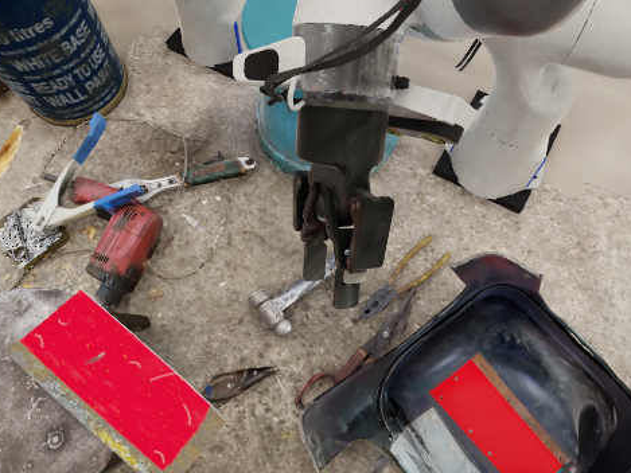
<question>How far is the red electric drill at (132, 235) from me, looking through this camera, in mm? Just the number.</question>
<answer>756</answer>
<question>Would you say the maroon handled tin snips at (396, 325) sits under 520 millimeters away from the camera?</question>
<answer>No.</answer>
<question>Along the viewing direction, how far away is the red rectangular panel at (156, 419), in mm? Just the number.</question>
<answer>464</answer>
<question>What's the camera depth reading for the green handled adjustable wrench at (213, 174), in mm? Just the number.</question>
<answer>844</answer>
<question>Please report the distance between the lens and the spot at (324, 188). (in mm) Just the number.</question>
<answer>384</answer>
<question>Which one's nearer, the spot at (166, 472) or the spot at (242, 375)?</question>
<answer>spot at (166, 472)</answer>
<question>Depth reading at the spot at (559, 360), in mm? Just the number.</question>
<answer>635</answer>
<question>Where along the depth axis is the spot at (343, 387), counting from the camera, in mm? Just the number.</question>
<answer>600</answer>
